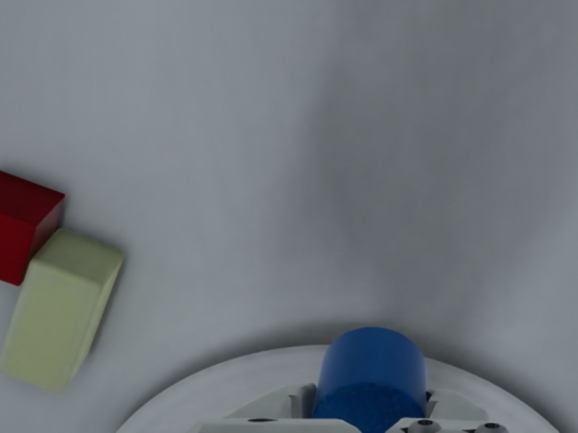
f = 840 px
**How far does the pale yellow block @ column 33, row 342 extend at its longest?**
4.4 centimeters.

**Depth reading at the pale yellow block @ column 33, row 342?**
23.3 centimeters.

